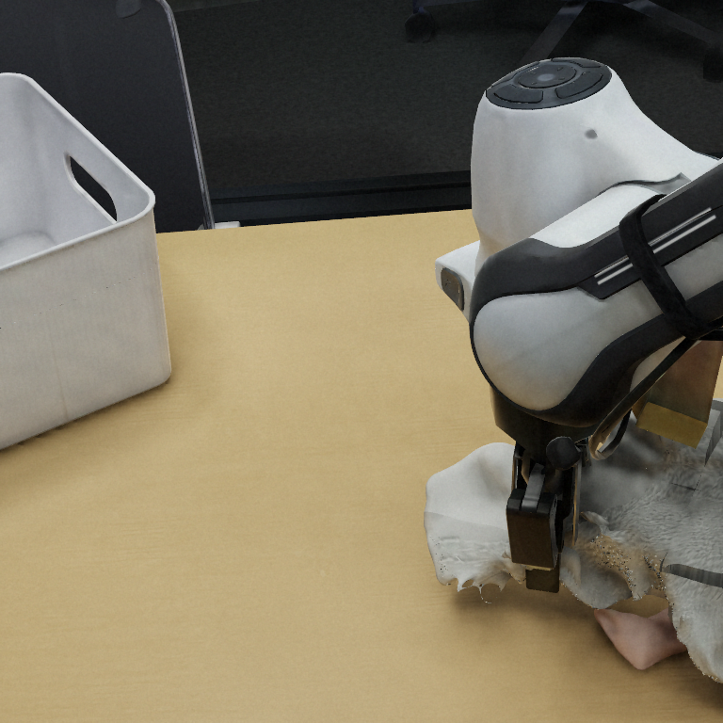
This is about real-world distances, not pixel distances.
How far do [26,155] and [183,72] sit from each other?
16.9 cm

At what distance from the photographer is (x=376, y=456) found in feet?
4.717

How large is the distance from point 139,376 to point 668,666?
0.492 meters

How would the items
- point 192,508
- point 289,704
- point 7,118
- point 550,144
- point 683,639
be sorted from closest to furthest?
point 550,144 < point 683,639 < point 289,704 < point 192,508 < point 7,118

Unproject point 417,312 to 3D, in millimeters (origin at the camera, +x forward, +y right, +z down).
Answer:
(1584, 46, -40)

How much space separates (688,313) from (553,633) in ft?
1.372

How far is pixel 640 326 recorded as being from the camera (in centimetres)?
93.2

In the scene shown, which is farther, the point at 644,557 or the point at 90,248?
the point at 90,248

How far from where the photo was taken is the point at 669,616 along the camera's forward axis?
124.2 cm

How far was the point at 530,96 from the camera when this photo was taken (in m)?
1.044

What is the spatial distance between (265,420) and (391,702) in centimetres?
31.6

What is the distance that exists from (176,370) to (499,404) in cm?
43.4

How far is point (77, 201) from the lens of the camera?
1.610 metres

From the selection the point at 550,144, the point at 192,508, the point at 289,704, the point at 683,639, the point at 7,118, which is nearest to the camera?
the point at 550,144

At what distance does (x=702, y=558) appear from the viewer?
1180mm

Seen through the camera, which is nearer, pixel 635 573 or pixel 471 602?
pixel 635 573

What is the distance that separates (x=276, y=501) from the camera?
1405 mm

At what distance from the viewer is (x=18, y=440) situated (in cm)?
147.9

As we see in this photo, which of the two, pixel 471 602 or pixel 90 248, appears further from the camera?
pixel 90 248

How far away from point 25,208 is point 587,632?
2.275ft

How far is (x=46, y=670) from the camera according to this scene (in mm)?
1284

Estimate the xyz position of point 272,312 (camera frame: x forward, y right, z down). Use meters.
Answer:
(1.601, -0.073, -0.041)

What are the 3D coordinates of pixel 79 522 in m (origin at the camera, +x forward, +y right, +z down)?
(1.404, -0.204, 0.116)
